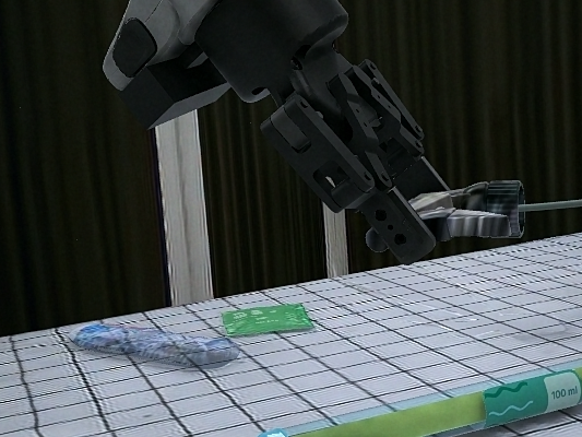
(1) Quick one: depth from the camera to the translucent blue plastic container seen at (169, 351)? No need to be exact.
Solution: Approximately 31in
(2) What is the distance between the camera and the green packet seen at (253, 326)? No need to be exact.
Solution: Approximately 35in
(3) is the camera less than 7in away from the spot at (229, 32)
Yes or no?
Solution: No
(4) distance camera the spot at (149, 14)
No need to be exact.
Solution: Approximately 19in
